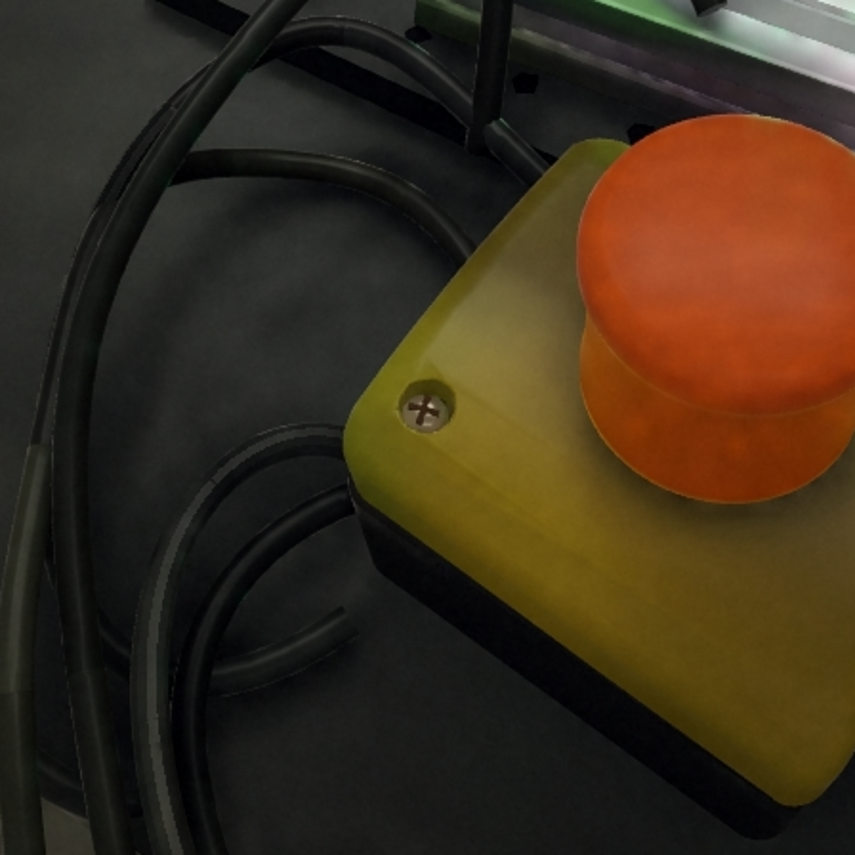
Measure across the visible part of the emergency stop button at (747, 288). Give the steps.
Real span ≈ 4.8 cm
Opposite edges: (747, 114), (747, 501)
Apparent span = 501 − 114 = 387 px
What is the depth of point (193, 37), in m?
0.309
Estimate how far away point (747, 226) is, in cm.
15.7
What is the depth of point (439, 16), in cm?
28.2
